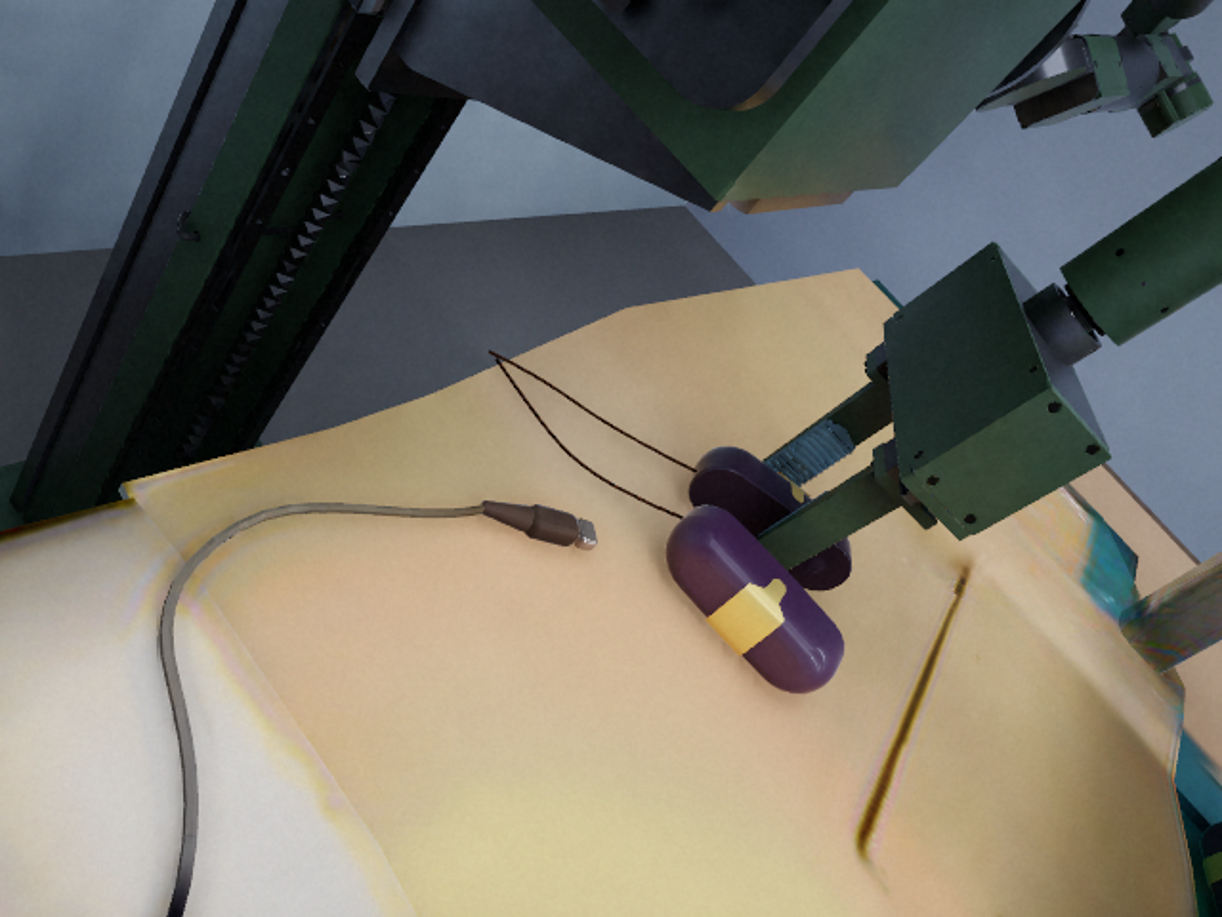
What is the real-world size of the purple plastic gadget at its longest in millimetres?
Looks like 99 millimetres.
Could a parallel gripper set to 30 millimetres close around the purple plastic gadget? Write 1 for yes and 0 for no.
0
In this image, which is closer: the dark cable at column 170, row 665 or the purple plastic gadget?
The dark cable, by the look of it.
